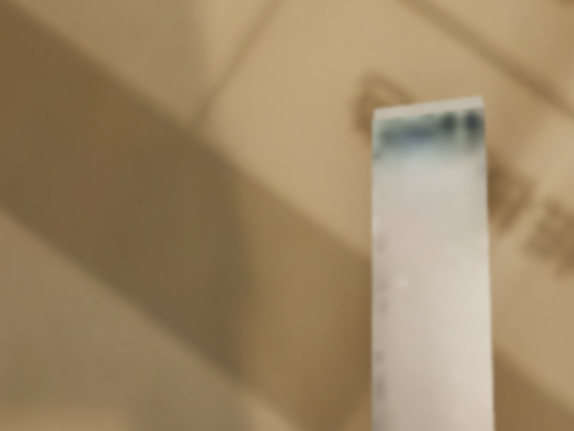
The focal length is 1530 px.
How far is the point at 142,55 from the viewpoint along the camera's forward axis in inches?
6.15

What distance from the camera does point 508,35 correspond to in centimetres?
15.1

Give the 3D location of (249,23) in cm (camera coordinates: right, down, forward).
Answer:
(-0.4, -1.9, 15.4)

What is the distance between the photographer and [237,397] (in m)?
0.158

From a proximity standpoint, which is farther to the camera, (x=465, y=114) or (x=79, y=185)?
(x=79, y=185)

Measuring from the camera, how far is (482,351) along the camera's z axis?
4.09 inches

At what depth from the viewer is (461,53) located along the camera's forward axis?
152 millimetres

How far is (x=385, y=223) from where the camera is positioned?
0.102 metres

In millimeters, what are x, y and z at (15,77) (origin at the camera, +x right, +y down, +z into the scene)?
(-28, -14, 158)

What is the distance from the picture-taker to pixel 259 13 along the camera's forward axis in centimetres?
15.4

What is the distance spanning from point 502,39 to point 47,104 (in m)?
0.047

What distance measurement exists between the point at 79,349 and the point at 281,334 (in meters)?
0.021

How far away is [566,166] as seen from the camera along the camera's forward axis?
15.1 centimetres

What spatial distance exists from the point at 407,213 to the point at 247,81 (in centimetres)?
5.6

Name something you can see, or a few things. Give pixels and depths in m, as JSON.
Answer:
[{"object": "short flat strip", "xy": [435, 367], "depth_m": 0.105}]

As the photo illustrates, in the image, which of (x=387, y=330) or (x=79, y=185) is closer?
(x=387, y=330)

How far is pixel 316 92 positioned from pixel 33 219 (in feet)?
0.106
